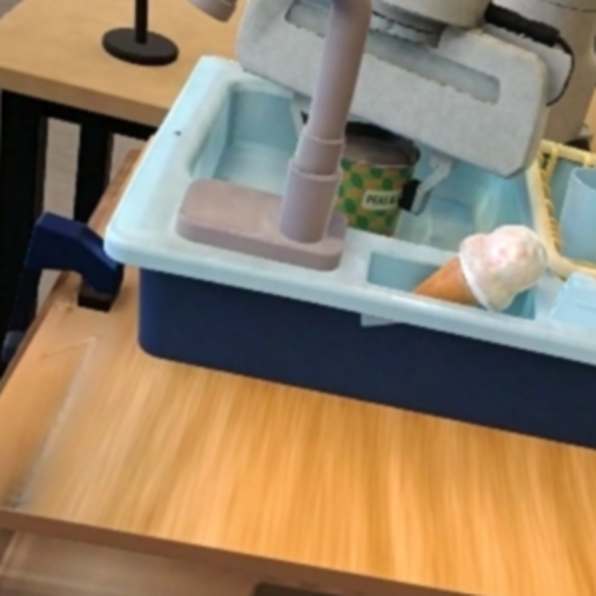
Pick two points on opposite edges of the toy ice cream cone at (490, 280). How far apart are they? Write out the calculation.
Real span ≈ 3.9 cm
Opposite edges: (460, 250), (511, 301)
Span in pixels = √((511 − 460)² + (301 − 250)²) = 72 px
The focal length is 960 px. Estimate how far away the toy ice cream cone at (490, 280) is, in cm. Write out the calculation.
Distance from the camera = focal length × real span / span in pixels = 960 × 3.9 / 72 = 52.0 cm
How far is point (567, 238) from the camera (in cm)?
60.4
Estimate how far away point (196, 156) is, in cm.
57.3
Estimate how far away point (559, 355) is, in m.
0.520
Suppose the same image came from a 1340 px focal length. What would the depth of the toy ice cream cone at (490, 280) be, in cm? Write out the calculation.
Distance from the camera = focal length × real span / span in pixels = 1340 × 3.9 / 72 = 72.6 cm
